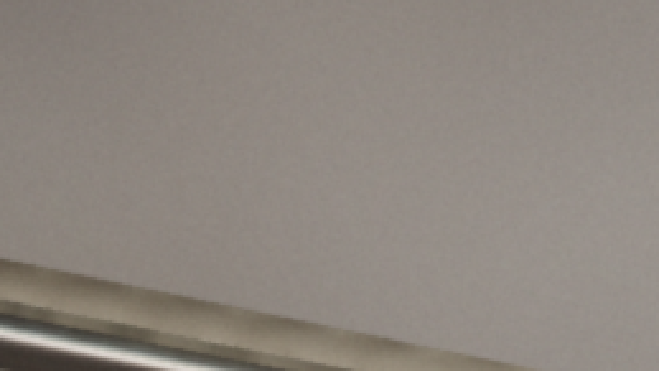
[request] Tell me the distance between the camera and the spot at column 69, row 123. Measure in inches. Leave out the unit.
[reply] 18.5
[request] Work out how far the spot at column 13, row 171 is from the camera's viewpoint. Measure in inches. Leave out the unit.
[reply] 18.9
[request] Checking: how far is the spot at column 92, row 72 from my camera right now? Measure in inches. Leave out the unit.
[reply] 18.1
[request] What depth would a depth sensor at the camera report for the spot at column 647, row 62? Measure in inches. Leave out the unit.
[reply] 18.1
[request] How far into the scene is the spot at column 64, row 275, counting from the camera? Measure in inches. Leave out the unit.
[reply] 19.7
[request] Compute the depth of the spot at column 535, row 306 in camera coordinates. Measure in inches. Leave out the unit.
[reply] 20.3
